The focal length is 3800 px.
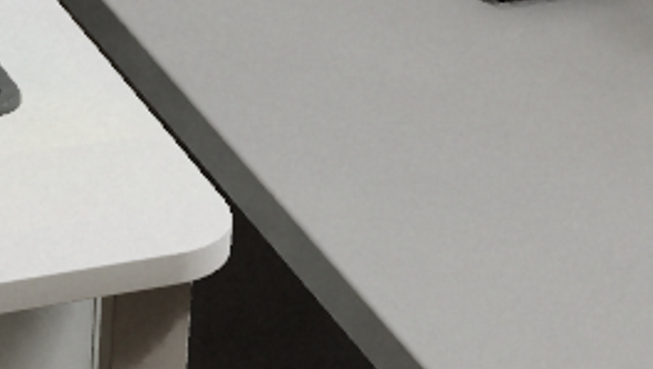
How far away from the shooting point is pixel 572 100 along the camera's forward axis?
1670mm

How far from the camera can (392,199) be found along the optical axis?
1.580 meters

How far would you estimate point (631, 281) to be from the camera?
1536 mm

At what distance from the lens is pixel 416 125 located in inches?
64.55

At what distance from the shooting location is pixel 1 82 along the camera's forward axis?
1.388m

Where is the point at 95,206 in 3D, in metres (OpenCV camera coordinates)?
(-0.081, 0.008, 1.321)

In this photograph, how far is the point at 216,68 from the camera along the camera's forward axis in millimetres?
1673

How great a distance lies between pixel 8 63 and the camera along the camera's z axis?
141.1 centimetres

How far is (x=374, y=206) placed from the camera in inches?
61.95

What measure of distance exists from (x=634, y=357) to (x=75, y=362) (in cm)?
22.2

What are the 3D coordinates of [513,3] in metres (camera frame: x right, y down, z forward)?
(0.086, -0.083, 1.751)

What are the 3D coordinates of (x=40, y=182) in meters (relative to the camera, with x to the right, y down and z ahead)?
(-0.100, -0.001, 1.333)

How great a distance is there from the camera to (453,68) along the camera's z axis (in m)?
1.689
